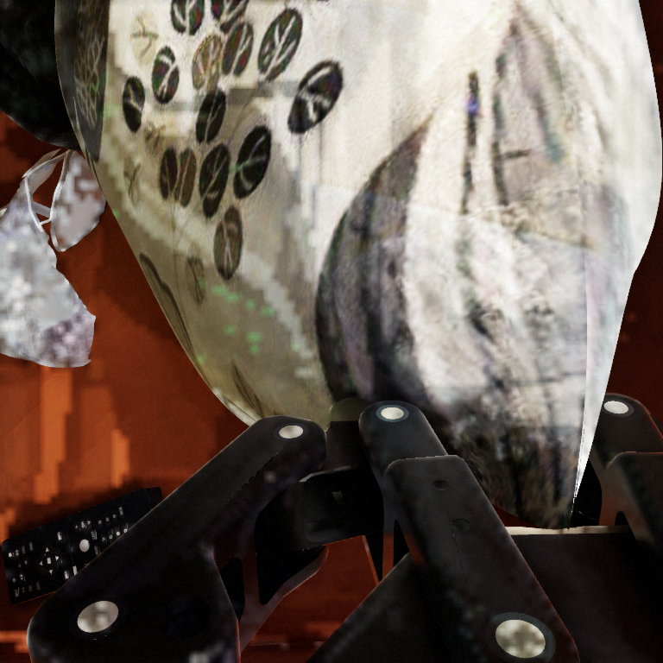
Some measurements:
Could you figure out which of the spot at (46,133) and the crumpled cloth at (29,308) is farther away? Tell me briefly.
The crumpled cloth at (29,308) sits farther back.
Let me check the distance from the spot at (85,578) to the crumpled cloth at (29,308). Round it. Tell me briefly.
Close to 50 cm.
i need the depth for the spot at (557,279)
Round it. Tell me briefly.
The spot at (557,279) sits about 12 cm away.
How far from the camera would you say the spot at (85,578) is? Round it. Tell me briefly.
The depth is 9 cm.
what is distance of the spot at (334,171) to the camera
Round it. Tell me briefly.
That's 15 cm.
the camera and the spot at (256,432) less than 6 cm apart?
No.
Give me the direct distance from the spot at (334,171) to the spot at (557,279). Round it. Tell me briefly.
6 cm
